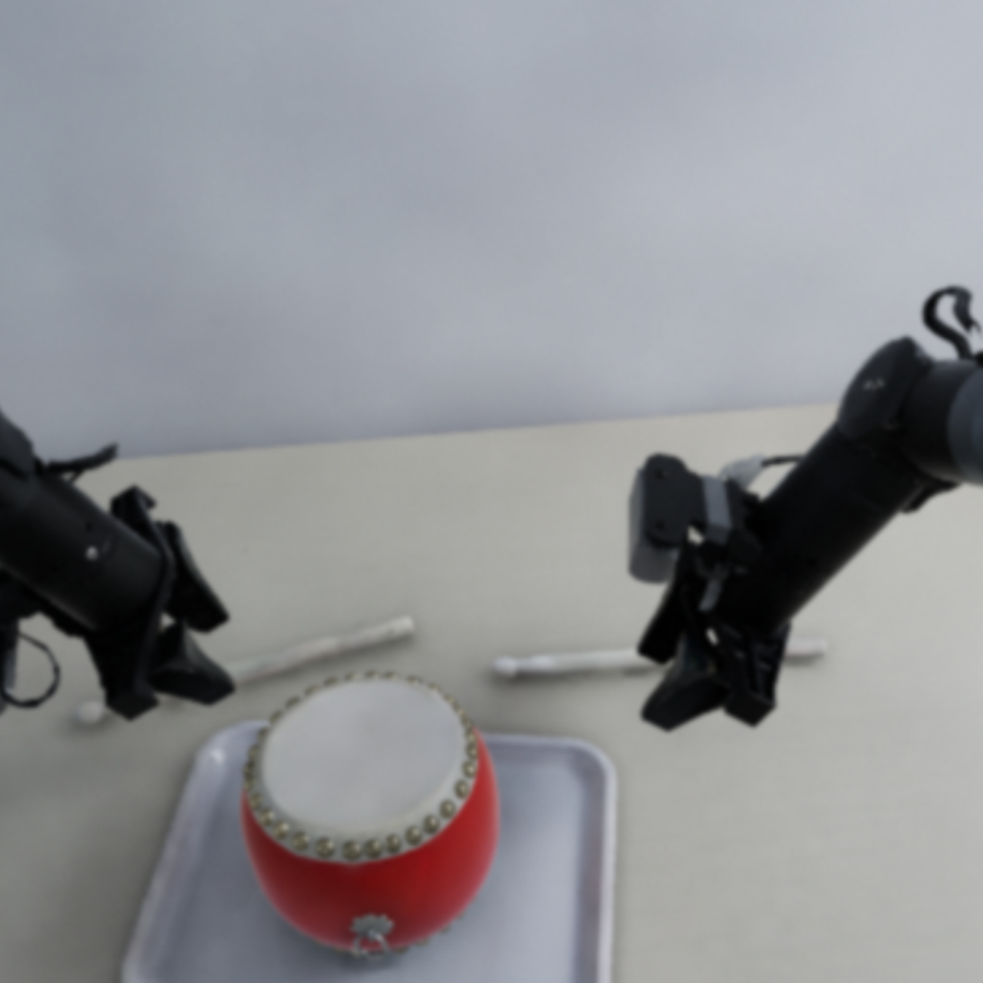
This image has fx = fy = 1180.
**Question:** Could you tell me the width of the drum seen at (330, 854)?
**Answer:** 0.135m

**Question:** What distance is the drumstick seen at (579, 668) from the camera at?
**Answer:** 0.796m

